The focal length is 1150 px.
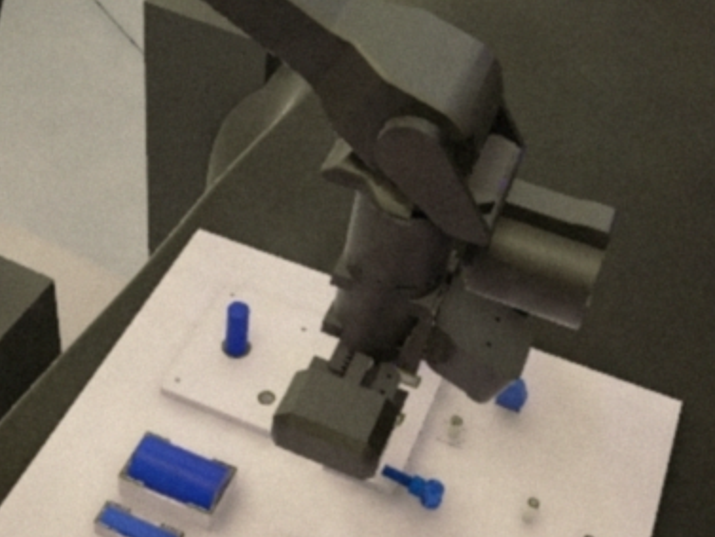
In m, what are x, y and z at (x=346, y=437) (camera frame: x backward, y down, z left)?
(-0.609, 0.089, 0.006)

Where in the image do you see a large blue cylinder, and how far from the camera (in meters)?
(158, 460), 0.716 meters

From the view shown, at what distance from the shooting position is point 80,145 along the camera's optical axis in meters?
2.085

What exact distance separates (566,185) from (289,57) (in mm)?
510

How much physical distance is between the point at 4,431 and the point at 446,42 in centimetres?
41.2

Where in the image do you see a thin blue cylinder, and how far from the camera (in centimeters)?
(148,530), 70.0 centimeters

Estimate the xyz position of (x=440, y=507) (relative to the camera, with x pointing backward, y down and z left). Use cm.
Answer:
(-75.5, 15.5, -5.4)

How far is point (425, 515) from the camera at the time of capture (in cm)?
75.0

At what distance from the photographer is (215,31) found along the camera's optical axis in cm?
112.1

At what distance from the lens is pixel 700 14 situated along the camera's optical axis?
1.219 meters

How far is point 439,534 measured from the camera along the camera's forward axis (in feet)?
2.433

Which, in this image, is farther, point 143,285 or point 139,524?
point 143,285

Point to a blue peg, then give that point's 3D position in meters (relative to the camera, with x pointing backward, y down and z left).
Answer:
[232, 321], at (-0.786, 0.037, 0.086)

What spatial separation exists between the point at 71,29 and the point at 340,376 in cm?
185.6

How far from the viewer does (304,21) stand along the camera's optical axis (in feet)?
1.723

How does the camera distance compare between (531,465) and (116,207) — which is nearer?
(531,465)

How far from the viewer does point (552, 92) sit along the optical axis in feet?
3.599

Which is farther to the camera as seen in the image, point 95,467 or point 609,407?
point 609,407

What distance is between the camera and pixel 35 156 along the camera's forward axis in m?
2.050

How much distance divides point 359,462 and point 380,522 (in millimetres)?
144
